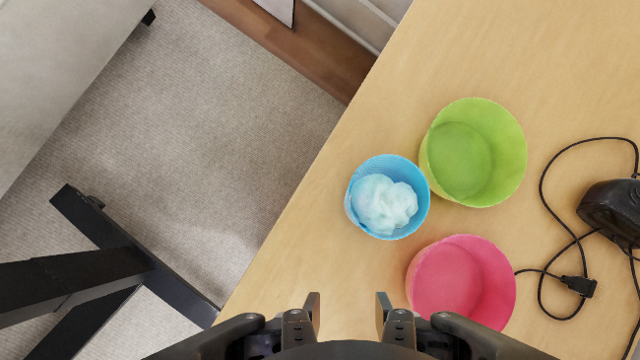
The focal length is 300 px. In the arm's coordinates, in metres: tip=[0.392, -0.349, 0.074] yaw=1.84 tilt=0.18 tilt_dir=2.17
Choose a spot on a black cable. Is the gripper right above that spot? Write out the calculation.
Black cable: at (588, 286)
Spot straight below the gripper: (324, 271)
Offset right in the image ≈ 0.320 m
Offset up in the image ≈ -0.023 m
Image right, in the arm's axes = (cos(yaw), sin(yaw)) = (cos(1.84), sin(1.84)) = (-0.266, 0.964)
Image up, in the arm's axes = (-sin(yaw), cos(yaw)) = (-0.964, -0.266)
Move = offset right × image right + offset up × image up = 0.320 × (-0.266, 0.964) + (-0.023) × (-0.964, -0.266) = (-0.063, 0.315) m
New position = tip + move = (0.392, -0.349) + (-0.063, 0.315) = (0.329, -0.034) m
Distance to move = √((-0.063)² + 0.315²) = 0.321 m
Lined up (within 0.02 m)? 0.321 ≥ 0.02, so no
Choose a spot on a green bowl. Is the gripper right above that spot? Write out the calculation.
Green bowl: at (465, 153)
Spot straight below the gripper: (324, 271)
Offset right in the image ≈ 0.171 m
Offset up in the image ≈ 0.139 m
Image right, in the arm's axes = (cos(yaw), sin(yaw)) = (cos(1.84), sin(1.84)) = (-0.266, 0.964)
Image up, in the arm's axes = (-sin(yaw), cos(yaw)) = (-0.964, -0.266)
Move = offset right × image right + offset up × image up = 0.171 × (-0.266, 0.964) + 0.139 × (-0.964, -0.266) = (-0.179, 0.128) m
New position = tip + move = (0.392, -0.349) + (-0.179, 0.128) = (0.213, -0.221) m
Distance to move = √((-0.179)² + 0.128²) = 0.220 m
Lined up (within 0.02 m)? 0.220 ≥ 0.02, so no
